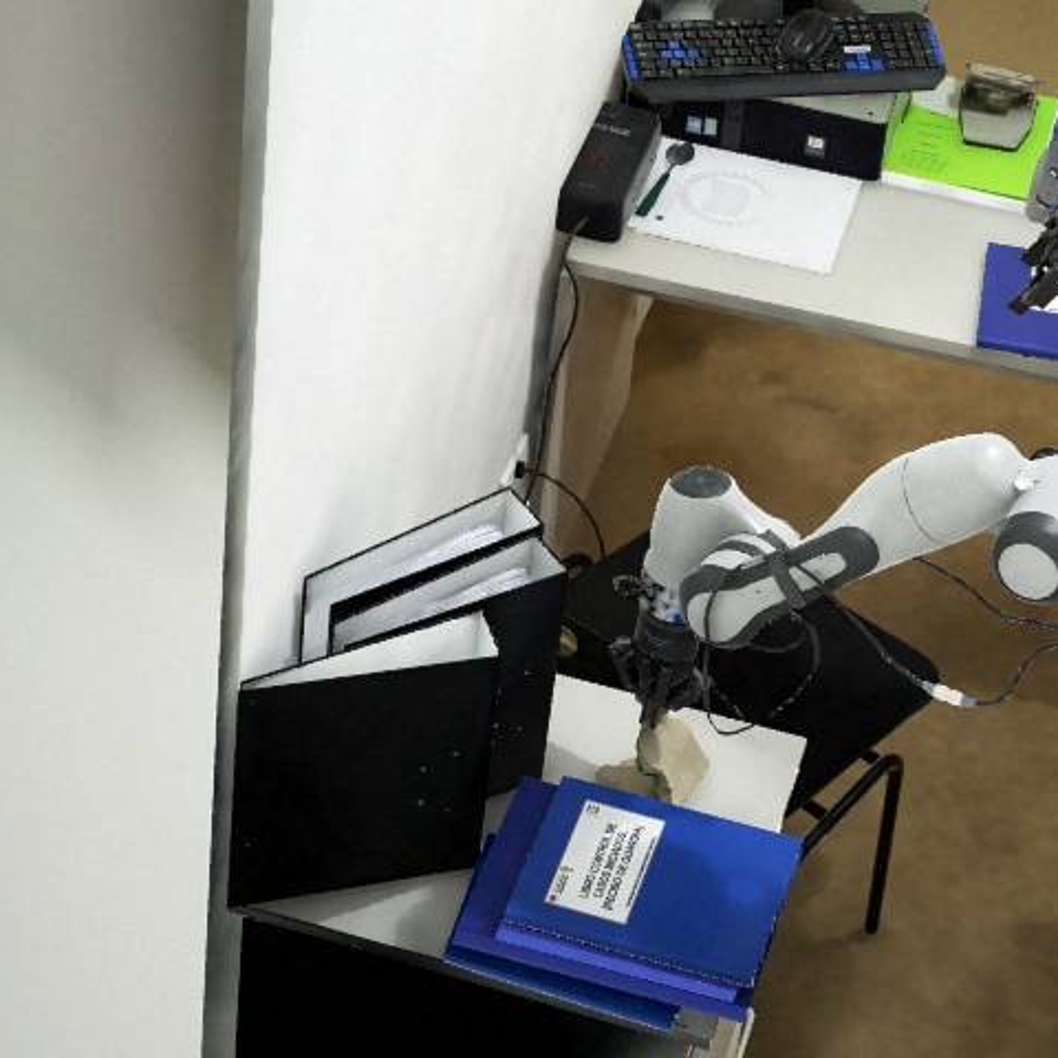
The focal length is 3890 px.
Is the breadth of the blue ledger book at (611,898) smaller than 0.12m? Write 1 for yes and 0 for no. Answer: 0
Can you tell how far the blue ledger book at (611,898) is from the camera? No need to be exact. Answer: about 4.4m
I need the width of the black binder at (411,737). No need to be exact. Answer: about 0.3m
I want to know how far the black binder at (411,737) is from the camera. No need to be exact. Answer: about 4.3m
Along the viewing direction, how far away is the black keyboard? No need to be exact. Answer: about 5.5m
